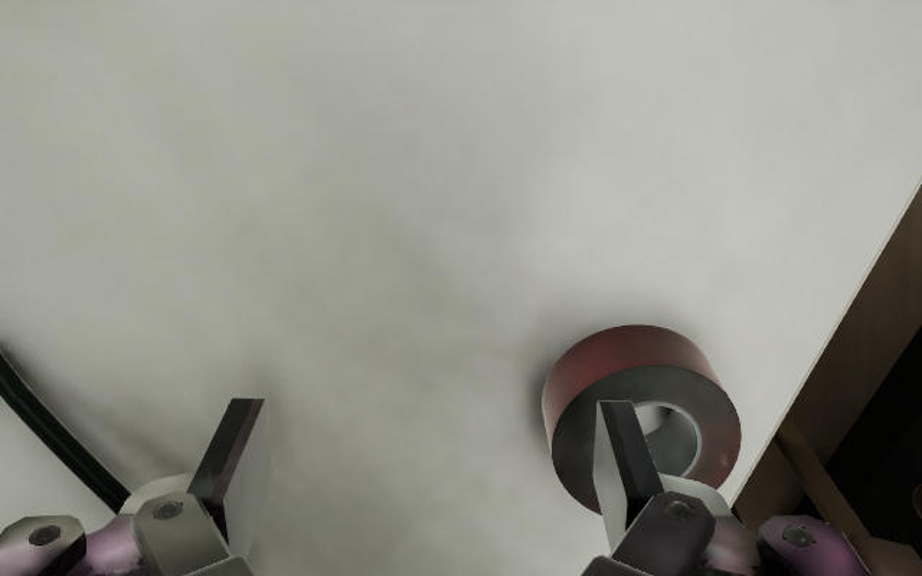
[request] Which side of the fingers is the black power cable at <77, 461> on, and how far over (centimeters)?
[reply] Estimate: 10.2 centimeters to the left.
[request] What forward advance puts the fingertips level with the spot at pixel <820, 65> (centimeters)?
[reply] About 4.8 centimeters, forward only.
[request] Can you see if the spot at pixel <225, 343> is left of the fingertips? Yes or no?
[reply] yes
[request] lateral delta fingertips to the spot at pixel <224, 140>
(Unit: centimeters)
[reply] Close to 5.5 centimeters to the left.
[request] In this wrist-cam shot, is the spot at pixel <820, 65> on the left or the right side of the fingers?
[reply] Right for the spot at pixel <820, 65>.
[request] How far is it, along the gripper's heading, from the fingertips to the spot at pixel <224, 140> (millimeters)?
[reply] Close to 46 millimeters.
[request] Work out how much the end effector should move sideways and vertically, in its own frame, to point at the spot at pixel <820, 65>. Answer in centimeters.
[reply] It's 9.7 centimeters to the right and 7.3 centimeters up in the gripper's frame.
